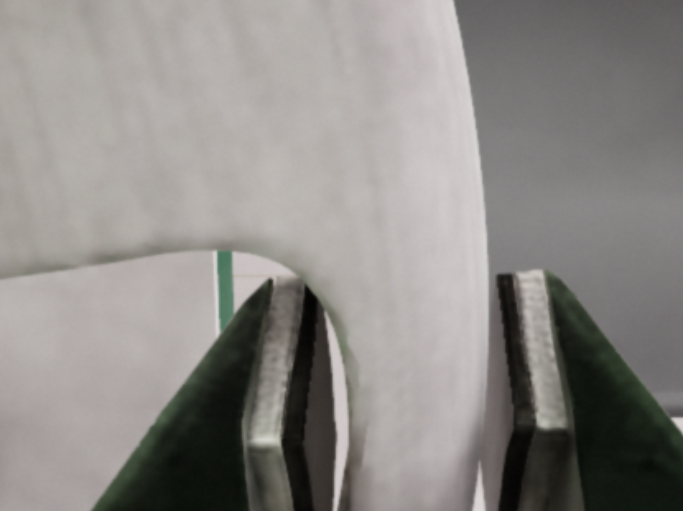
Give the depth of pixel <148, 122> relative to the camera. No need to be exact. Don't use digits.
seven centimetres
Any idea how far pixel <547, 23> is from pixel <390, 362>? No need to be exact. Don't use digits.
sixty-nine centimetres
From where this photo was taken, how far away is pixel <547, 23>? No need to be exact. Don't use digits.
seventy-one centimetres
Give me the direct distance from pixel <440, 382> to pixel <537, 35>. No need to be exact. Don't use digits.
sixty-eight centimetres
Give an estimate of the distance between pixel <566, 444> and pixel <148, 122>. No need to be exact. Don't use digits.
five centimetres
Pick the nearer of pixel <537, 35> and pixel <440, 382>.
pixel <440, 382>
